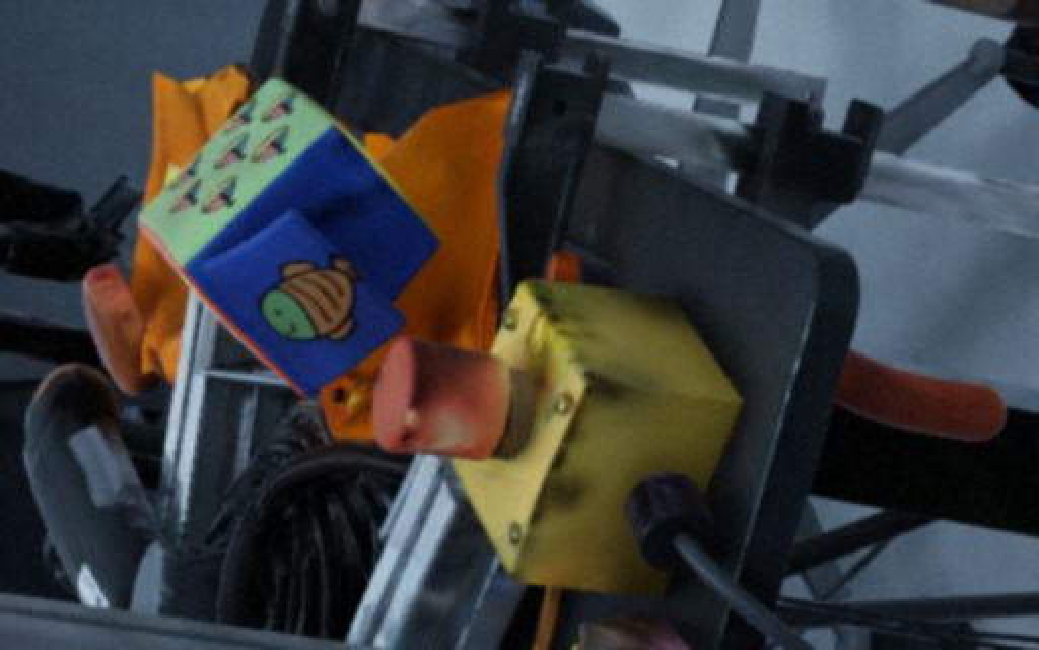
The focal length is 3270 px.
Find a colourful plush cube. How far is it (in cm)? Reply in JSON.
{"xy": [264, 252], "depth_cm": 116.2}
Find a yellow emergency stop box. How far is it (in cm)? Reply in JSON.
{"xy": [615, 423], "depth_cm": 102.4}
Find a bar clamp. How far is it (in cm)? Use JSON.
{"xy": [816, 169], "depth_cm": 116.2}
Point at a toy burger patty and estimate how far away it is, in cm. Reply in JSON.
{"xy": [108, 334], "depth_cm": 151.5}
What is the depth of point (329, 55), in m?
1.375
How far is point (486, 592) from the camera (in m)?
1.122
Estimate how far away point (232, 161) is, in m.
1.207
